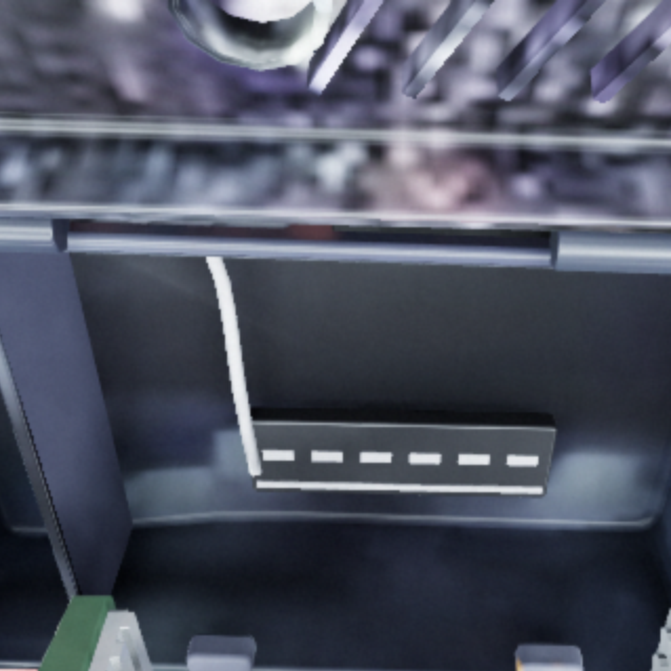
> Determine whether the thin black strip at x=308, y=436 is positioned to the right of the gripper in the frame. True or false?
false
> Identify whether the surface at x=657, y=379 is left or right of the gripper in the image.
right
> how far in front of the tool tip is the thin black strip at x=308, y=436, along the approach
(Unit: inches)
1.3 inches
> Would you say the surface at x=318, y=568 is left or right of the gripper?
left
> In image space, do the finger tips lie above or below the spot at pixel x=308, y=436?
below
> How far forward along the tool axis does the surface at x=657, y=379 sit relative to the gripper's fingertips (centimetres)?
3.9 centimetres
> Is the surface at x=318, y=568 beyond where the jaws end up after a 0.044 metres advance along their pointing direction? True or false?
false
